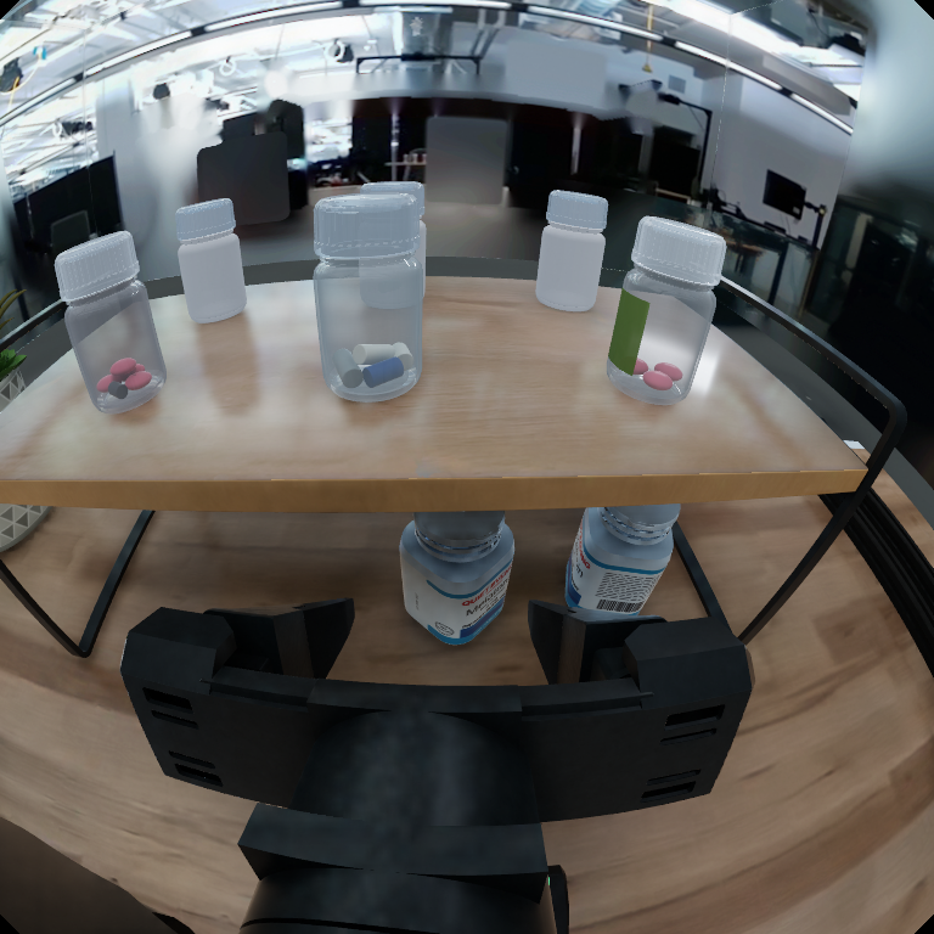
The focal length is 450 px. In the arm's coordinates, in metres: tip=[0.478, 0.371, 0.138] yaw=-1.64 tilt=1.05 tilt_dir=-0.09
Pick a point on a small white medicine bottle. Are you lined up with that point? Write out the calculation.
Small white medicine bottle: at (217, 281)
Going straight down, the gripper lands at: (439, 654)
Offset right in the image ≈ -0.121 m
Offset up in the image ≈ 0.092 m
Image right, in the arm's axes = (cos(yaw), sin(yaw)) = (cos(-1.64), sin(-1.64)) = (-0.069, -0.998)
Image up, in the arm's axes = (-sin(yaw), cos(yaw)) = (0.998, -0.069)
Move = offset right × image right + offset up × image up = -0.121 × (-0.069, -0.998) + 0.092 × (0.998, -0.069) = (0.100, 0.114) m
New position = tip + move = (0.478, 0.371) + (0.100, 0.114) = (0.578, 0.485) m
Distance to move = √(0.100² + 0.114²) = 0.152 m
Lined up (within 0.02 m)? 0.152 ≥ 0.02, so no
